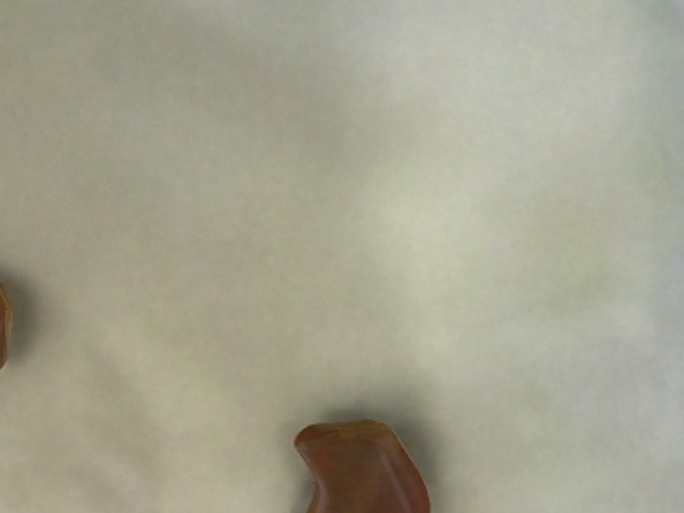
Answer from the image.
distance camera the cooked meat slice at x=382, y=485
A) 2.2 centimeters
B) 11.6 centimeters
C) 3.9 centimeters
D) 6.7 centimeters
B
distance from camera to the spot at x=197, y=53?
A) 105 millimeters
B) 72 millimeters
A
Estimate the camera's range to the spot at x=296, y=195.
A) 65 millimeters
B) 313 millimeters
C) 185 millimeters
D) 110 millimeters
D
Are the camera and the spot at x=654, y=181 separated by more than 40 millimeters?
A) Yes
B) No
A
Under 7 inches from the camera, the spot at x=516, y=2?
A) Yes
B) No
A
